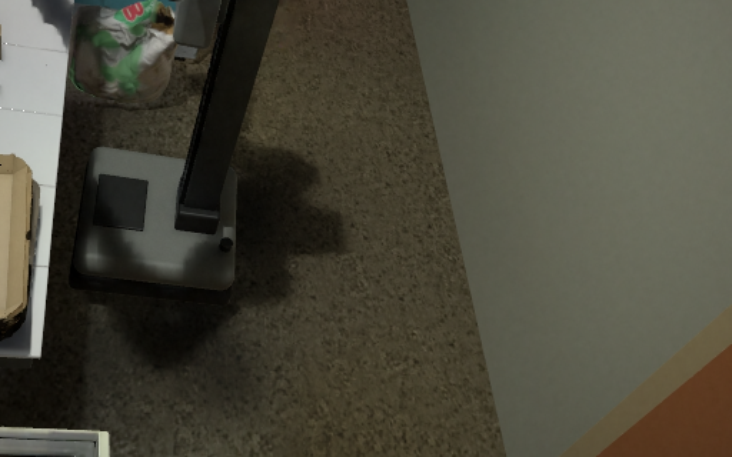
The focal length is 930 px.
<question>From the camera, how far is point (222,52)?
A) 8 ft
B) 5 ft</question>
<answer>A</answer>
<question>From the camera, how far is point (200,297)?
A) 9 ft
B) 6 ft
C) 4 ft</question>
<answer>A</answer>
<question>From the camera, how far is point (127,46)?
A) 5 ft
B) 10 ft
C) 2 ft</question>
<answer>B</answer>
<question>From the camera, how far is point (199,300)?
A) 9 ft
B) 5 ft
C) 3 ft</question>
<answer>A</answer>
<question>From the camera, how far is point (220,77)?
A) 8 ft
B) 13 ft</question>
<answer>A</answer>
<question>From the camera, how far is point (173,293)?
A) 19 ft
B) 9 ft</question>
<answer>B</answer>
